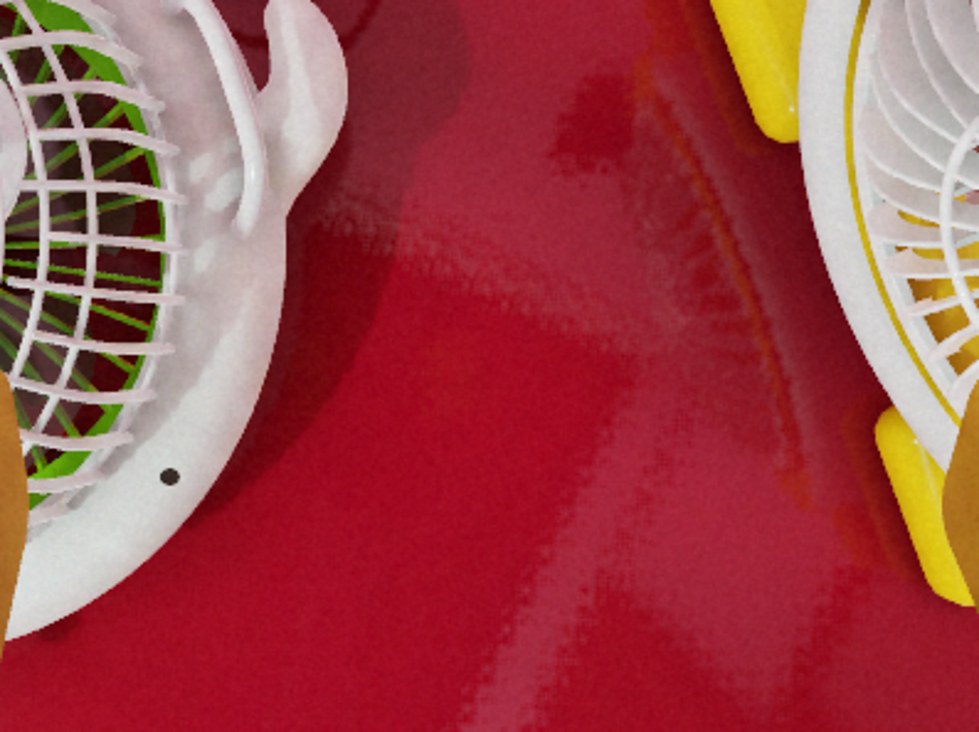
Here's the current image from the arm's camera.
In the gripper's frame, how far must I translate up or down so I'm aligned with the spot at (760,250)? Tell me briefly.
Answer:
Go 0.100 metres down.
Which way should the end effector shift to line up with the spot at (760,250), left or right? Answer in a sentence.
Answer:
To reach the spot at (760,250), the hand has to go right.
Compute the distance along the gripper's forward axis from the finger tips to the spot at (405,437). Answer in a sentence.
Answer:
For the fingertips to be even with the spot at (405,437), the arm must advance 0.241 metres.
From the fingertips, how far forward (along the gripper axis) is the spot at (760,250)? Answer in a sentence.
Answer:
The gripper's remaining advance to be level with the spot at (760,250) is 0.269 metres.
